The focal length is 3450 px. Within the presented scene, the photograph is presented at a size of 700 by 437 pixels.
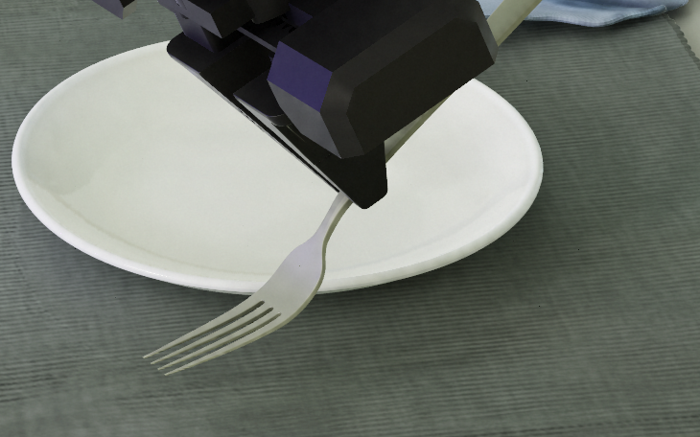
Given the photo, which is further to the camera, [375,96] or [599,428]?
[599,428]

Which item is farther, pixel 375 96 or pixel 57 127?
pixel 57 127

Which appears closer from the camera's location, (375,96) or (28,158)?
(375,96)

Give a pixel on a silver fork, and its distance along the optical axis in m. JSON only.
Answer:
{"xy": [278, 307], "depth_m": 1.160}

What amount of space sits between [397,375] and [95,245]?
0.118 meters

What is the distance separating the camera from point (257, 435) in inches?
45.63

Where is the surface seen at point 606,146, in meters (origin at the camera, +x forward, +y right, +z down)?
(1.341, 0.100, -0.028)

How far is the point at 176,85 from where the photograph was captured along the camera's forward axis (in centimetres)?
134.5

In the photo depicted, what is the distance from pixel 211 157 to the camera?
51.62 inches

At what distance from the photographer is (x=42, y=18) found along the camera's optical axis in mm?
1428

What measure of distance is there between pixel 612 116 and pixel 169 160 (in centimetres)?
18.1

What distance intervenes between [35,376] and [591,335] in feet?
0.644

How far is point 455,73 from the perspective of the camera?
1.053m

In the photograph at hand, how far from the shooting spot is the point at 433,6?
104.7cm

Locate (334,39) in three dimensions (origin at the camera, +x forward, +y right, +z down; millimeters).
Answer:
(1052, -5, -55)

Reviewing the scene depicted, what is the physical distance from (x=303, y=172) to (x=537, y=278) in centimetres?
10.6

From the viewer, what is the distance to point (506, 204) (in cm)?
126.0

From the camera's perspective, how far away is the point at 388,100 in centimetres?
104.4
